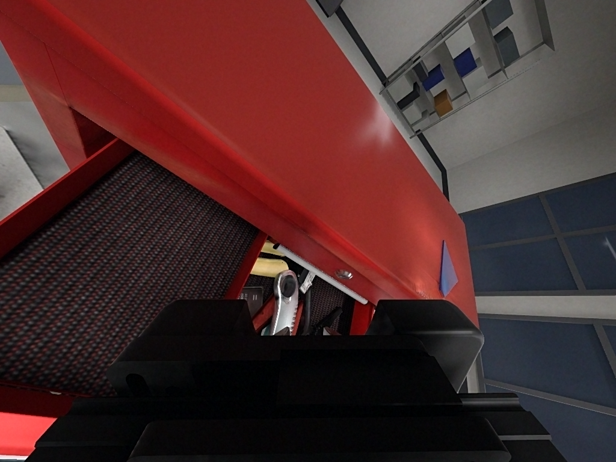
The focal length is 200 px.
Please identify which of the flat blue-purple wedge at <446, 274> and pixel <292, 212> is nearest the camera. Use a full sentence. Of the flat blue-purple wedge at <446, 274> and pixel <292, 212>, the shallower in depth is pixel <292, 212>.
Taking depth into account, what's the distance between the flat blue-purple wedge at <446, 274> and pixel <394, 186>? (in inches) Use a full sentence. The Euclidean distance from the flat blue-purple wedge at <446, 274> to pixel <394, 186> measures 6.2 in.
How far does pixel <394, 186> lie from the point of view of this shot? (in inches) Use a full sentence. Pixel <394, 186> appears at a camera distance of 10.7 in.
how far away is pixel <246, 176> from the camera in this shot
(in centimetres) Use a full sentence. The camera is separated from pixel <246, 176> by 14.6 cm.
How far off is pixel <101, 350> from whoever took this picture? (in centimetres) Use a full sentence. Seen from the camera, pixel <101, 350> lies at a depth of 14.8 cm.
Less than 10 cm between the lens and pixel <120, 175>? No
